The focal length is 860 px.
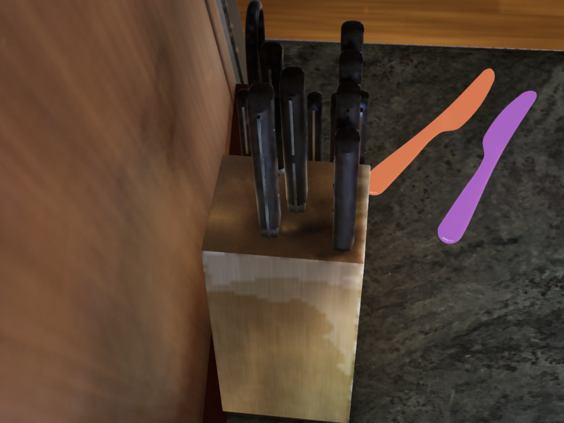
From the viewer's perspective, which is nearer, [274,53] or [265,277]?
[274,53]

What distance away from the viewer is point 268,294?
1.961 feet

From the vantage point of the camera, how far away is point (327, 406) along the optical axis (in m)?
0.707

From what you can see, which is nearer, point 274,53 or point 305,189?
point 274,53

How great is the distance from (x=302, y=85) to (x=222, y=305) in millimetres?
196

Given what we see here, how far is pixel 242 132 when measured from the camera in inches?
24.18

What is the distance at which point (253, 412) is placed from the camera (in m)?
0.730

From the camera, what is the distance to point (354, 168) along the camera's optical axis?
49.3 cm

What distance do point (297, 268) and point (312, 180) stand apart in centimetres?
7.2

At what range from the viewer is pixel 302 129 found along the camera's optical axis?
51.2 cm

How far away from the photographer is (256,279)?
1.923ft

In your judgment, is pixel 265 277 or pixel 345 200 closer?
pixel 345 200

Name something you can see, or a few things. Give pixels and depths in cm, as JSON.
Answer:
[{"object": "purple knife", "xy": [464, 207], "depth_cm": 78.8}, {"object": "orange knife", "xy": [386, 176], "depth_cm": 80.2}]

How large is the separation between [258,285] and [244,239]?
1.46 inches

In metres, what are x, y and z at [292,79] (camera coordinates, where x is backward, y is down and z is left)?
(-0.488, -0.075, -0.006)

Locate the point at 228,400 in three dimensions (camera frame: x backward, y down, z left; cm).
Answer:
(-72.0, 15.9, 4.5)

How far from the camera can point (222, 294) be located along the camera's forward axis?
60.4cm

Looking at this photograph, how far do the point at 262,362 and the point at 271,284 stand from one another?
10.3 cm
